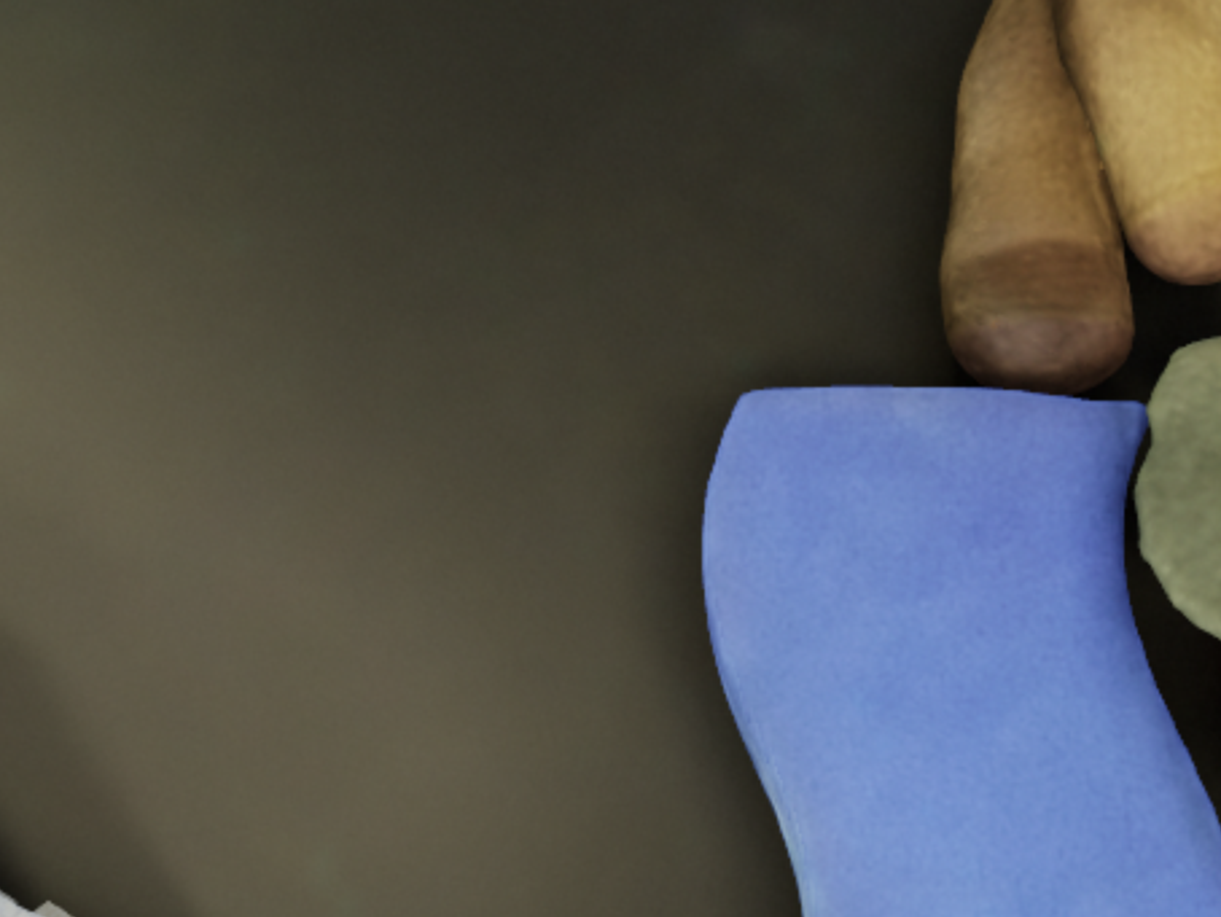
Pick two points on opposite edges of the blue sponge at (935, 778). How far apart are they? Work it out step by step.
Actual size: about 6.1 cm
Edge pixels: (766, 794), (1188, 755)
Apparent size = sqrt((1188 - 766)^2 + (794 - 755)^2) = 424 px
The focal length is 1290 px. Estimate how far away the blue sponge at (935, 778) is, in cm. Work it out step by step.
Distance = focal length * actual size / apparent size = 1290 * 6.1 / 424 = 18.6 cm
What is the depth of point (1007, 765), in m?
0.184
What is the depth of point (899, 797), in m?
0.182
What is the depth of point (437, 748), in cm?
19.0
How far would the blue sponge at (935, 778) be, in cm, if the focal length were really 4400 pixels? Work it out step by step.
Distance = focal length * actual size / apparent size = 4400 * 6.1 / 424 = 63.3 cm
